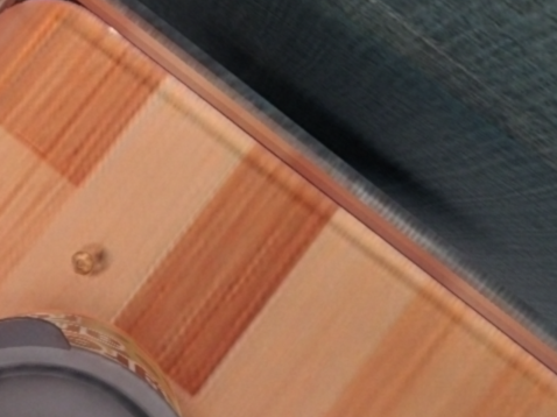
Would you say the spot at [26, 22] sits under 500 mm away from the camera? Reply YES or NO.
YES
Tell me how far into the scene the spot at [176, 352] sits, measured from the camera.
234 mm
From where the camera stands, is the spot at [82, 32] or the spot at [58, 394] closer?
The spot at [58, 394]
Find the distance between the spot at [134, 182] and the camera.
232 mm
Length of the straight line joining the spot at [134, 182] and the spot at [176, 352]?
47 mm
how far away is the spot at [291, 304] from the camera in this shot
238 mm
